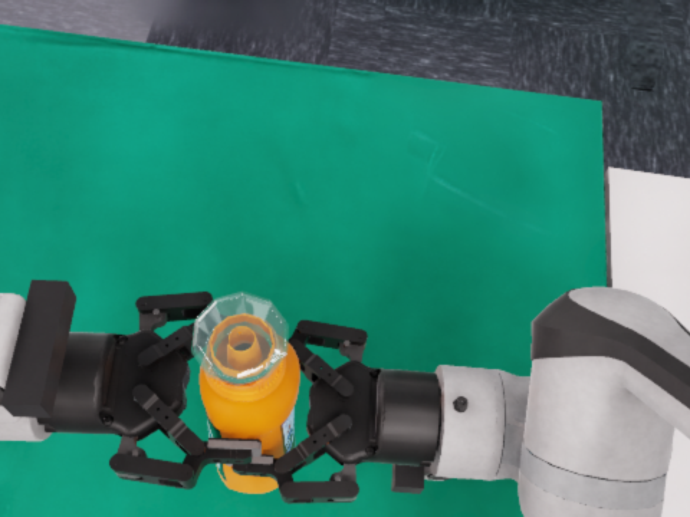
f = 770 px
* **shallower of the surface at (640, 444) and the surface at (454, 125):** surface at (640, 444)
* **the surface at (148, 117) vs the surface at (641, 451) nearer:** surface at (641, 451)
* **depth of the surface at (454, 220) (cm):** 100.2
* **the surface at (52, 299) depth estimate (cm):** 52.1
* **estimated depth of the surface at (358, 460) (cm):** 59.5
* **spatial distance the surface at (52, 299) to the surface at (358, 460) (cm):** 25.8
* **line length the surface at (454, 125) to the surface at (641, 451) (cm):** 66.7
